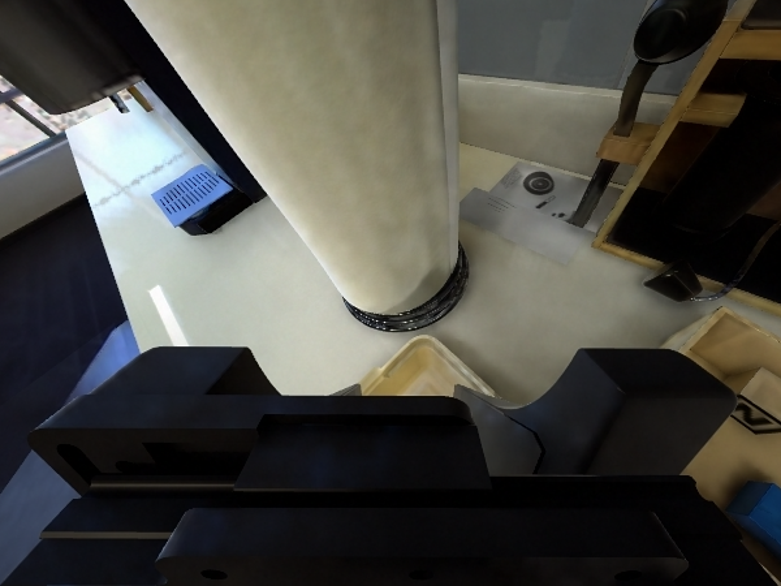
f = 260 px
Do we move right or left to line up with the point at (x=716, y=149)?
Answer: right
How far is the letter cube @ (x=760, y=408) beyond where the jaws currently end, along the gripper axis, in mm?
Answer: 12 millimetres
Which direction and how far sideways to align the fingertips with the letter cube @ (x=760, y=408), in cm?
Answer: right: 24.0 centimetres
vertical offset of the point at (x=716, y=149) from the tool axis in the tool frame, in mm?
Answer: up: 125 millimetres
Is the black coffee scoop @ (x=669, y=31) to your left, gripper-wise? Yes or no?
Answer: no
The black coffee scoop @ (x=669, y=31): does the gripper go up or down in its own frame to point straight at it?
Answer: up
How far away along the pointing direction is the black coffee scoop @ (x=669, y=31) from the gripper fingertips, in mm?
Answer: 111 millimetres
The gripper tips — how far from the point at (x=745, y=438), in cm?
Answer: 25.6 centimetres
